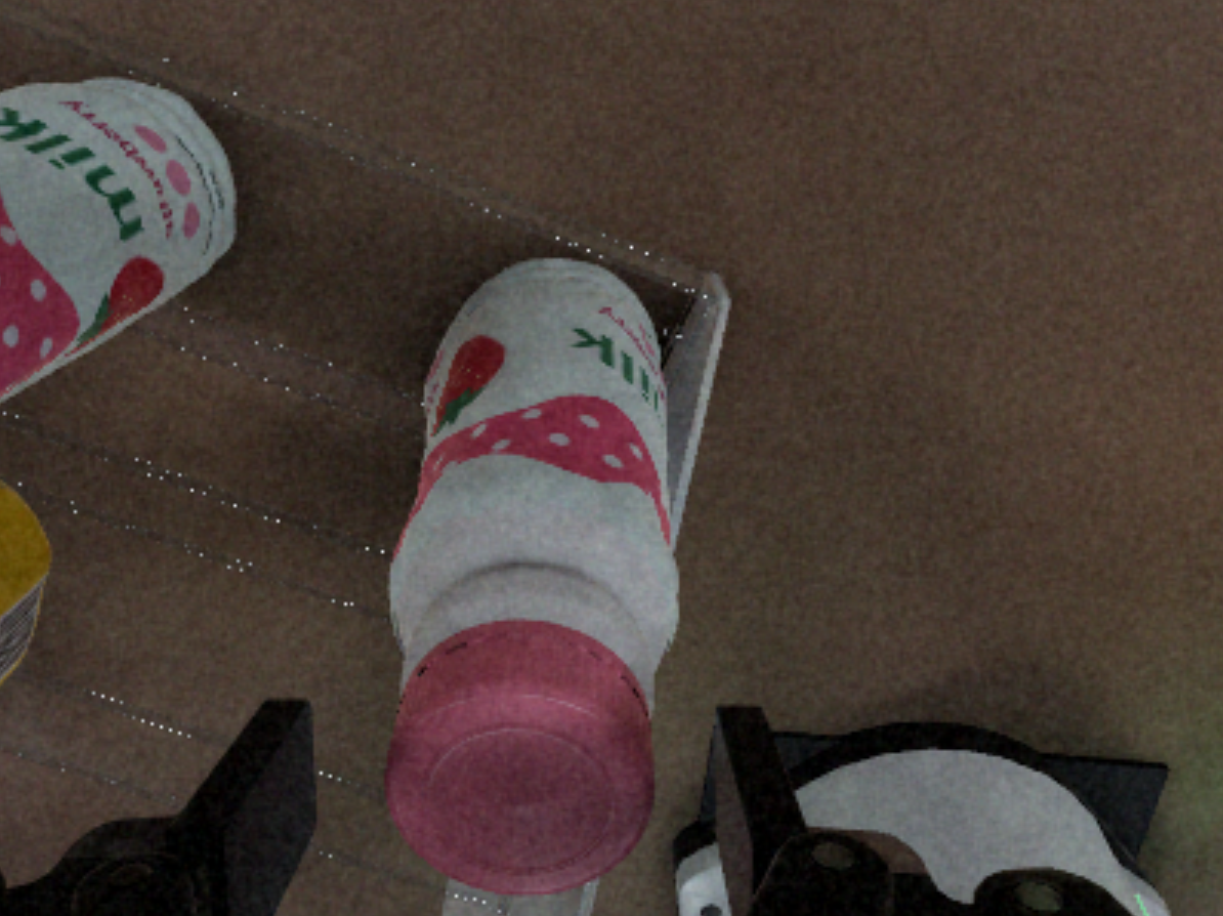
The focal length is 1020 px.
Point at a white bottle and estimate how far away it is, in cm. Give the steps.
Location: (514, 394)
Endpoints: (421, 470), (669, 492)
Apparent span = √((669 - 421)² + (492 - 470)²) = 249 px
Physical span ≈ 5.4 cm
Distance = focal length · physical span / apparent span = 1020 · 5.4 / 249 = 22.1 cm
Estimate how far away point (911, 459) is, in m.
0.344
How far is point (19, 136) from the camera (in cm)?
22.9
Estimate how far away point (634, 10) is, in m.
0.296
